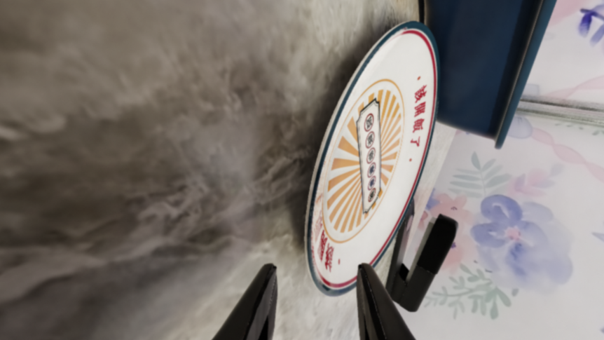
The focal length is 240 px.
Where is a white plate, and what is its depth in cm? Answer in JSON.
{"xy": [359, 219], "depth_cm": 18.1}
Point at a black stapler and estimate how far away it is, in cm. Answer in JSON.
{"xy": [406, 295], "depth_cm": 32.2}
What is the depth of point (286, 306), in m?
0.14
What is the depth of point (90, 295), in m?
0.06
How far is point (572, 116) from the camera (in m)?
0.47
